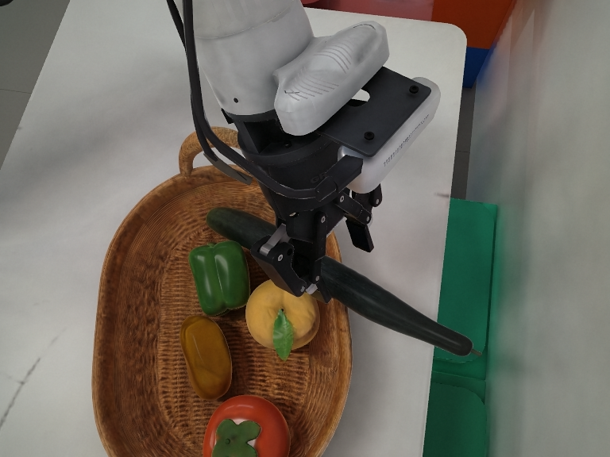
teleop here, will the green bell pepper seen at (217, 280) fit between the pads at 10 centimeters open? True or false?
True

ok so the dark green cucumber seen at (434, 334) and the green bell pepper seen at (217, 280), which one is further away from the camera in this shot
Probably the green bell pepper.

